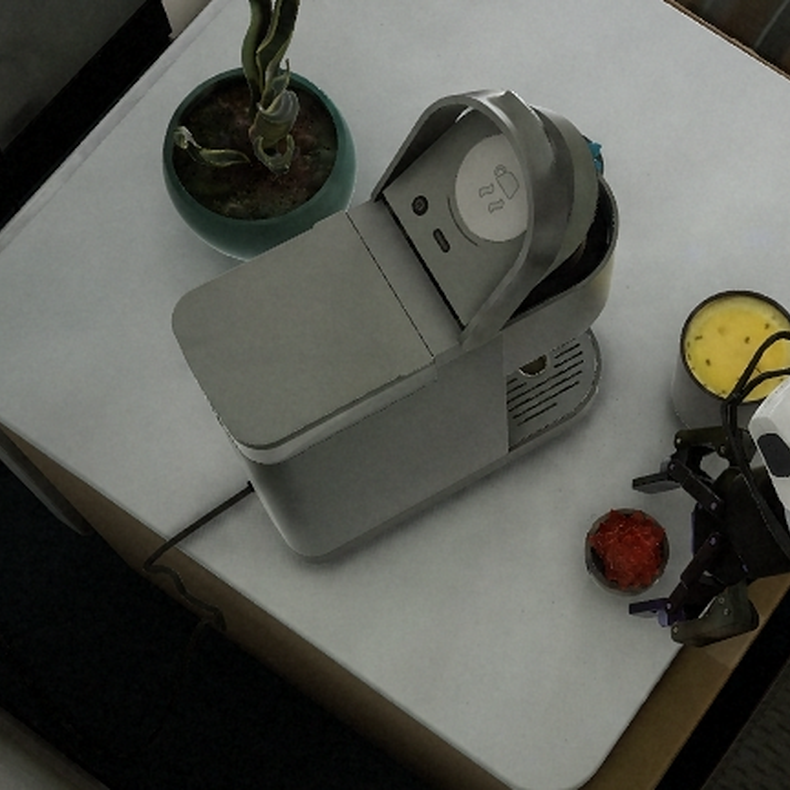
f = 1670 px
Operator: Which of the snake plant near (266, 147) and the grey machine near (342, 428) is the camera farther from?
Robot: the snake plant
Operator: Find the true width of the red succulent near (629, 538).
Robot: 62 millimetres
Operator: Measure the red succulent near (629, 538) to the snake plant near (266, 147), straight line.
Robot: 382 millimetres
